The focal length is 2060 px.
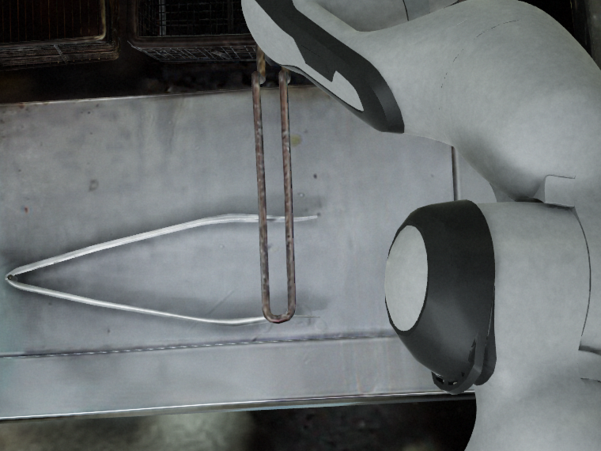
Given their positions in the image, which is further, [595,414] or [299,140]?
[299,140]

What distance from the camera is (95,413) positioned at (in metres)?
1.852

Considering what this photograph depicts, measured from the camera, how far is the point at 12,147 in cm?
190.2

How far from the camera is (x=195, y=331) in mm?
1864

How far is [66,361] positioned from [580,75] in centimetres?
69.6

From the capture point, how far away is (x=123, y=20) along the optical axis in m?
1.957

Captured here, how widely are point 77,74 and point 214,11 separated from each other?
0.144 meters

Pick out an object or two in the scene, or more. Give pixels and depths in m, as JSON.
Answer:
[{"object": "dark wire fryer basket", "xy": [196, 42], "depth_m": 1.820}]

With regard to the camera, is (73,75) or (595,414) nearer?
(595,414)

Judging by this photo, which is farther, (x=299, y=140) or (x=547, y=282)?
(x=299, y=140)

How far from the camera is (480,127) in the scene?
4.384 feet

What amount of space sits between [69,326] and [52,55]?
249 millimetres

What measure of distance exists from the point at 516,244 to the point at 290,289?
1.484ft

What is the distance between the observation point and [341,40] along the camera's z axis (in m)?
1.488

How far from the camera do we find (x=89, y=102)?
190.5 centimetres

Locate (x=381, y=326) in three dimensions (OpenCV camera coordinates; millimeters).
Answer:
(73, 91, 1858)

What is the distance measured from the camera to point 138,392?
1851mm

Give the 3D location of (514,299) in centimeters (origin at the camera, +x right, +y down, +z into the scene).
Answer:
(13.2, 4.6, 127.0)
